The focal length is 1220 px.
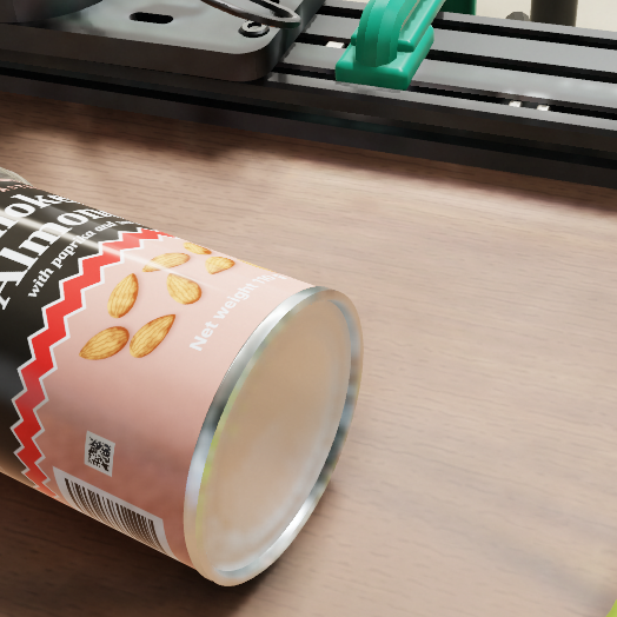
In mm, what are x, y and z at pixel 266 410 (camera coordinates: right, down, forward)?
(-9, 21, 249)

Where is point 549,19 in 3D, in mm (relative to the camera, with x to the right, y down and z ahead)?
(277, -334, 1430)

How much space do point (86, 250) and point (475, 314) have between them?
4.79 inches

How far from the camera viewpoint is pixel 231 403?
0.752 feet

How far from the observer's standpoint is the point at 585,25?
194.0 centimetres

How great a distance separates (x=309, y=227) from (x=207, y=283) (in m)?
0.12

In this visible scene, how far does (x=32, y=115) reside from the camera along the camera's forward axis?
0.43m

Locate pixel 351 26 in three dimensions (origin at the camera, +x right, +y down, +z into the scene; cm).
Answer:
(1.4, -9.6, 41.5)

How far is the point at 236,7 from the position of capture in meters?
0.36

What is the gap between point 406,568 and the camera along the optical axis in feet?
0.90

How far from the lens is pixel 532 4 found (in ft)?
4.72

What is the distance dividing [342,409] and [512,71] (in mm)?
152

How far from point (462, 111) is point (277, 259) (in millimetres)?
73

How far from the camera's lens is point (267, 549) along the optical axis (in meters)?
0.27

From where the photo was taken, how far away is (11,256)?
10.18 inches

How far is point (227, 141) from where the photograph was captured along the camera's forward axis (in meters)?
0.41
